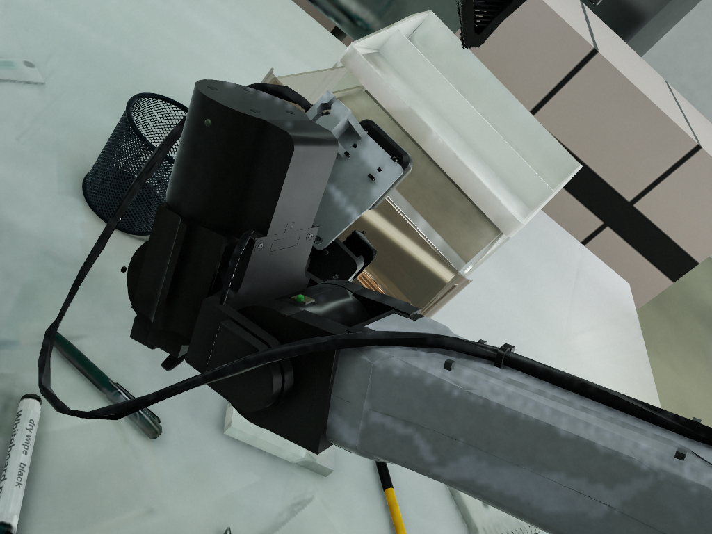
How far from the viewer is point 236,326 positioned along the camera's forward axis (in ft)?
1.124

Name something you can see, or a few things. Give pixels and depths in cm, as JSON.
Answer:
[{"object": "dark green pen", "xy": [97, 376], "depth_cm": 54.6}, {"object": "black mesh pen holder", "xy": [102, 197], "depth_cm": 65.5}, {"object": "white marker", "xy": [33, 405], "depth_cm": 49.5}, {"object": "translucent flat strip", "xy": [9, 73], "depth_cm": 70.9}]

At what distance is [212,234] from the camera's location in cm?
36.6

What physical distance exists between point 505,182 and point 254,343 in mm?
468

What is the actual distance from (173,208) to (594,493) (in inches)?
8.86

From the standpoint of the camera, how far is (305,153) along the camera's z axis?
0.350 m

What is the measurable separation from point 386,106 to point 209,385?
393 mm

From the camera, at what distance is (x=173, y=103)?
680 millimetres

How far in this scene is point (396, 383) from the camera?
1.053ft

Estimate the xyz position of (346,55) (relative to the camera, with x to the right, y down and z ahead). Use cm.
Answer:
(-0.8, -18.5, 68.2)

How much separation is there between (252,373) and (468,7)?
1.418 ft

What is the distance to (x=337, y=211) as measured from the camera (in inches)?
17.72

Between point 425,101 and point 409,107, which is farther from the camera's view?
point 425,101

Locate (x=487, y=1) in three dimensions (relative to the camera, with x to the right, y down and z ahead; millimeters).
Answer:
(114, -229, 671)

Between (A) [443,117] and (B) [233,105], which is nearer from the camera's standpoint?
(B) [233,105]

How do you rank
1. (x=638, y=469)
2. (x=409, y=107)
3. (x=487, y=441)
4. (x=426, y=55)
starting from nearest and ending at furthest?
(x=638, y=469)
(x=487, y=441)
(x=409, y=107)
(x=426, y=55)

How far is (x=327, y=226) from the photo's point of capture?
45.4cm

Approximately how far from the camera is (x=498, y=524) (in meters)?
0.728
